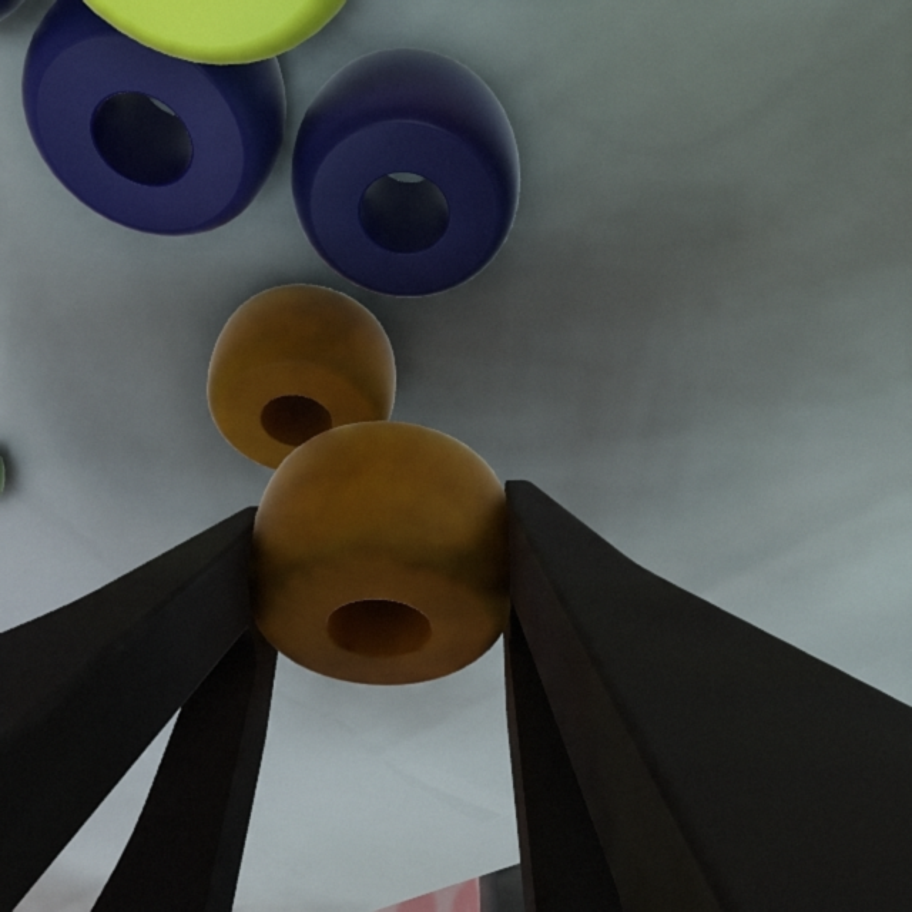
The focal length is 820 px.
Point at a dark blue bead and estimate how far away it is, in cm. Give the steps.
Location: (413, 113)
Edges: (405, 47), (405, 297)
Size in pixels = 297 - 47 = 250 px
Actual size ≈ 2.9 cm
Distance = focal length × actual size / size in pixels = 820 × 2.9 / 250 = 9.5 cm
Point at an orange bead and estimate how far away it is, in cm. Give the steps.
Location: (295, 332)
Edges: (209, 406), (384, 330)
Size in pixels = √((384 - 209)² + (406 - 330)²) = 191 px
Actual size ≈ 2.8 cm
Distance = focal length × actual size / size in pixels = 820 × 2.8 / 191 = 12.0 cm
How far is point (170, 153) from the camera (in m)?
0.101
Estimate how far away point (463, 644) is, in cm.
8.5
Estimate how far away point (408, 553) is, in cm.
7.5
